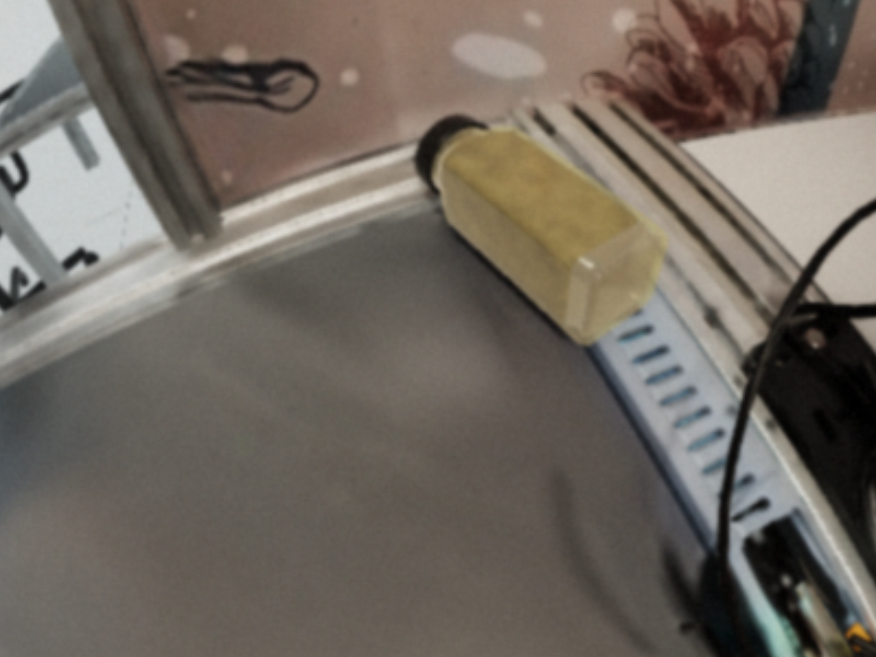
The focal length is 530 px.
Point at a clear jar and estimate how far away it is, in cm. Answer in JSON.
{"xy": [522, 226], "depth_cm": 20.0}
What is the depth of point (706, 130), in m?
0.400
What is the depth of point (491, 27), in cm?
27.3
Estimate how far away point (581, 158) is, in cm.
29.7
